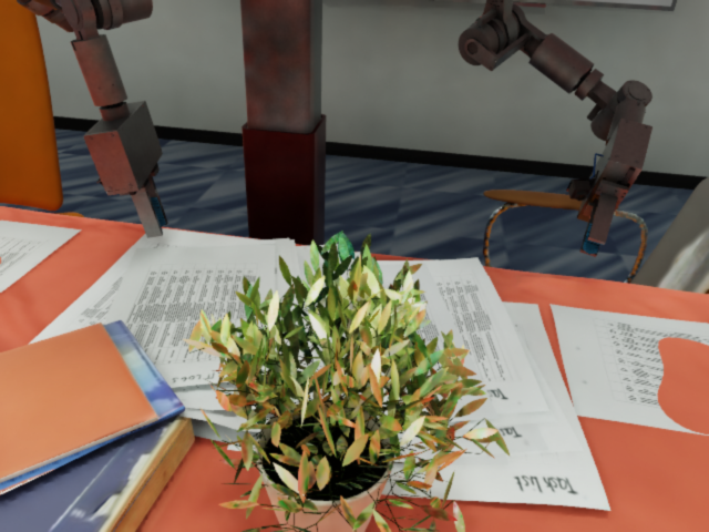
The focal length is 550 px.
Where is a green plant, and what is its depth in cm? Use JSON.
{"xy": [307, 464], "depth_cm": 31.8}
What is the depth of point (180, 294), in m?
0.76
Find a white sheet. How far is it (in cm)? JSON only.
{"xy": [102, 290], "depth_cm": 76.4}
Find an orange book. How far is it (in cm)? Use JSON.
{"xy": [61, 378], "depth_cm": 55.6}
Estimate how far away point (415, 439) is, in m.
0.57
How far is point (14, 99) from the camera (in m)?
1.46
